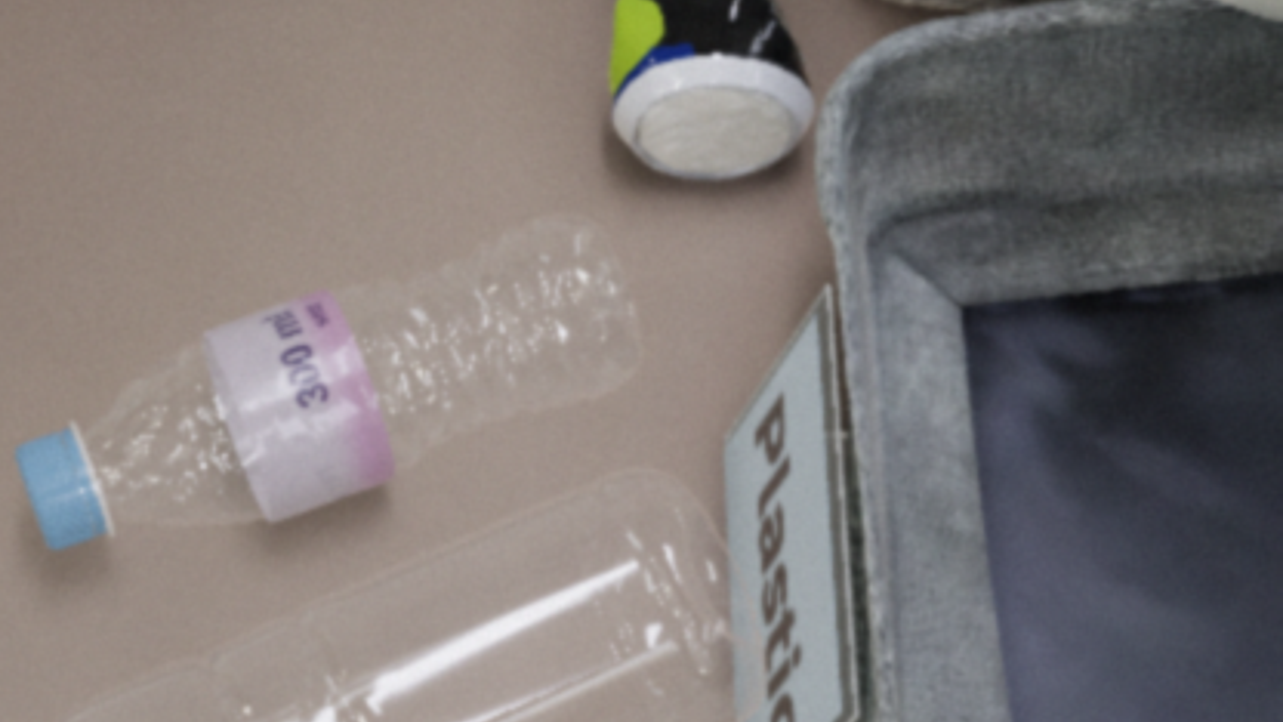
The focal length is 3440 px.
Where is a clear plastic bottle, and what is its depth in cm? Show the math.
Pixel: (380, 359)
Edge pixels: (89, 479), (628, 288)
Span in the image = √((628 − 89)² + (479 − 288)²) = 572 px
Real span ≈ 15.1 cm
Depth = focal length × real span / span in the image = 3440 × 15.1 / 572 = 90.8 cm
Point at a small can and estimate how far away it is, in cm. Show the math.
Pixel: (676, 72)
Edge pixels: (610, 81), (807, 81)
Span in the image = 807 − 610 = 197 px
Real span ≈ 5.4 cm
Depth = focal length × real span / span in the image = 3440 × 5.4 / 197 = 94.3 cm
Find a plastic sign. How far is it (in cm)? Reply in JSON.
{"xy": [775, 485], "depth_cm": 89.4}
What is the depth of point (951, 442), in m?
0.926
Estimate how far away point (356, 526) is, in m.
0.935
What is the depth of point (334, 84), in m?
1.009
